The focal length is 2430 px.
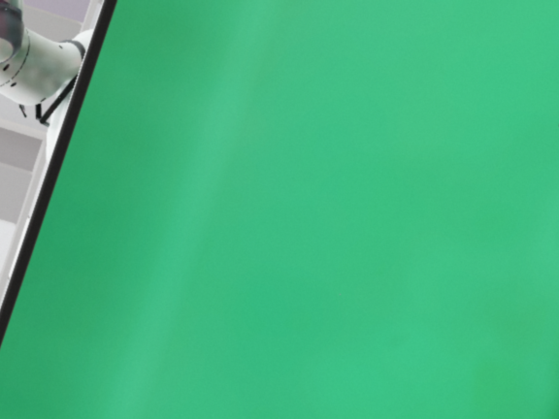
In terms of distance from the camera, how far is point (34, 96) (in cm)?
383.3

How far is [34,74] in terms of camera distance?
12.483 ft

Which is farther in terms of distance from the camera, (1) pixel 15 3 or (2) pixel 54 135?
(2) pixel 54 135

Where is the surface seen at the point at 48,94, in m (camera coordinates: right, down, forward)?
(-0.365, -0.181, 3.839)

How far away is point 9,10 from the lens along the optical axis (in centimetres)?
362.0

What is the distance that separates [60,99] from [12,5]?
28.3 cm

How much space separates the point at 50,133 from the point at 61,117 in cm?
3.1

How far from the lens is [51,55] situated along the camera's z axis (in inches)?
150.78

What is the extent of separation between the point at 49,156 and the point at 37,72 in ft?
0.538

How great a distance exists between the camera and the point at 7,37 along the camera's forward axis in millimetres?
3628

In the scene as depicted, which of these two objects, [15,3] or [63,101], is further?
[63,101]

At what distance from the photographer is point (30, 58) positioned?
379.3cm

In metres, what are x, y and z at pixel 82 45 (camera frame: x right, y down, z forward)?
(-0.316, -0.264, 3.915)

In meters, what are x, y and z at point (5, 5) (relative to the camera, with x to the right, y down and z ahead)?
(-0.407, -0.303, 3.614)

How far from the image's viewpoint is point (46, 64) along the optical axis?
150.26 inches

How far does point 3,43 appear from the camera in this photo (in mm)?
3631

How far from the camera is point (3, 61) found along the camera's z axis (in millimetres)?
3674

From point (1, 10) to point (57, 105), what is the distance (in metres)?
0.310

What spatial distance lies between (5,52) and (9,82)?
6.06 inches

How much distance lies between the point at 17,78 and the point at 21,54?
0.126 feet
